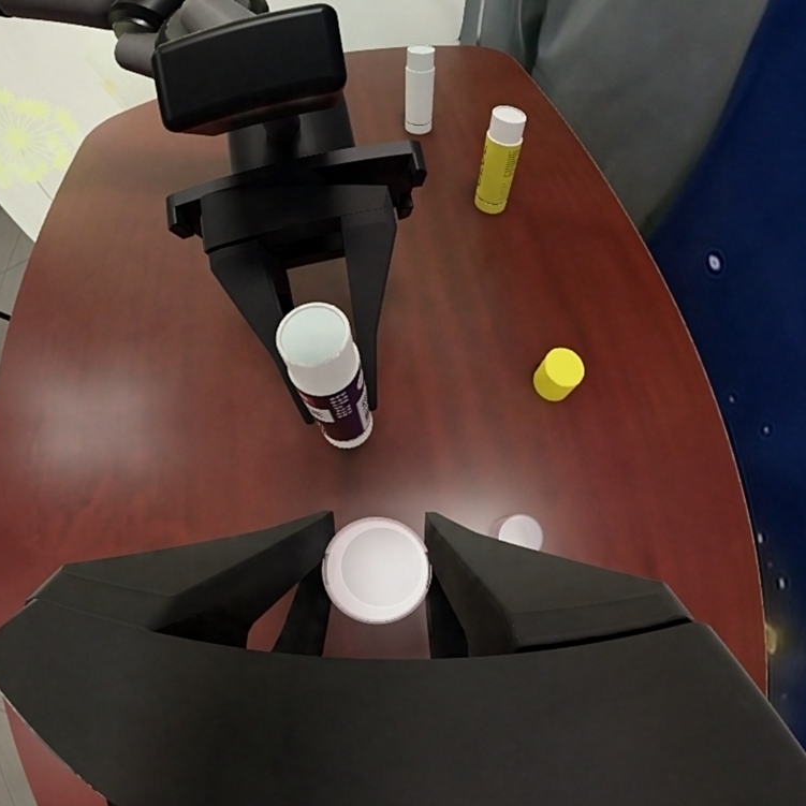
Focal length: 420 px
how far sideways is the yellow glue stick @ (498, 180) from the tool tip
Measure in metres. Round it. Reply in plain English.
The sideways correction needed to align the end effector with the yellow glue stick @ (498, 180) is 0.08 metres right.
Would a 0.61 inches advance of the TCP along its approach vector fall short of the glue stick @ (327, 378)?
Yep.
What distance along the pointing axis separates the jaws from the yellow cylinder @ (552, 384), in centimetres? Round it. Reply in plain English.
Depth-wise, along the approach, the yellow cylinder @ (552, 384) lies in front of the fingers by 14 centimetres.
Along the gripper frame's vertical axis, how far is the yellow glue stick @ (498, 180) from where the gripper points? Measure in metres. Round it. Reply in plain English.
In the gripper's own frame, the vertical correction needed to align with the yellow glue stick @ (498, 180) is 0.15 metres up.
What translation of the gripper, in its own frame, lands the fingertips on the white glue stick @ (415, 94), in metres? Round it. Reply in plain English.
Using the gripper's own axes, the move from the fingertips to the white glue stick @ (415, 94) is 0.02 metres right, 0.25 metres up and 0.26 metres forward.
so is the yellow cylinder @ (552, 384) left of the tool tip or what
Nope.
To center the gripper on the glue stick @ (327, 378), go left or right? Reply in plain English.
To bring the tool in line with the glue stick @ (327, 378), nudge it left.
